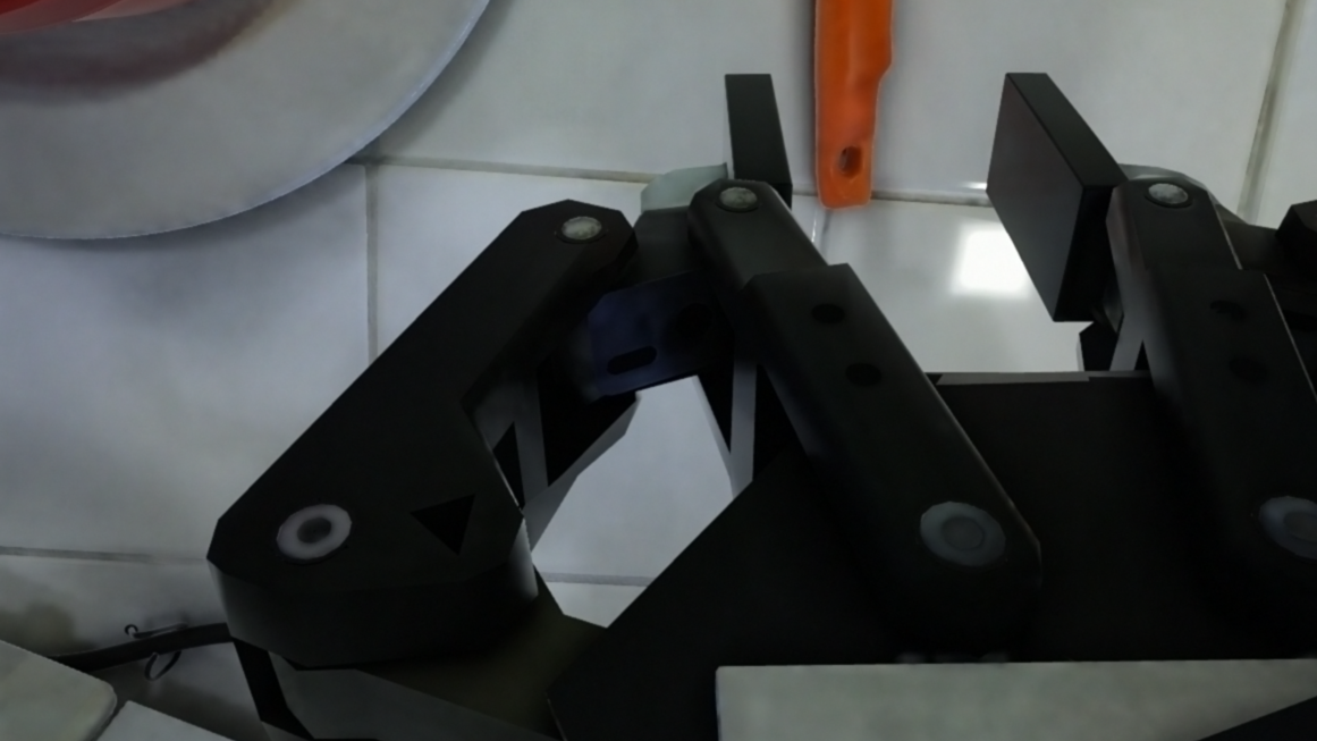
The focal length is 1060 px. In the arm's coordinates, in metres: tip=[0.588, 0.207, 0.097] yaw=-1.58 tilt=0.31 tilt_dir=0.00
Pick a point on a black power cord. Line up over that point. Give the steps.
Black power cord: pixel (90, 660)
Going straight down, the gripper lands at: (823, 79)
Offset right in the image ≈ -0.190 m
Offset up in the image ≈ -0.152 m
Image right, in the arm's axes = (cos(yaw), sin(yaw)) = (cos(-1.58), sin(-1.58)) = (-0.009, -1.000)
Image up, in the arm's axes = (-sin(yaw), cos(yaw)) = (1.000, -0.009)
Move = offset right × image right + offset up × image up = -0.190 × (-0.009, -1.000) + (-0.152) × (1.000, -0.009) = (-0.150, 0.191) m
Target = tip + move = (0.588, 0.207) + (-0.150, 0.191) = (0.438, 0.398) m
Length of the move = √((-0.150)² + 0.191²) = 0.243 m
Already lined up (within 0.02 m)? 0.243 ≥ 0.02, so no
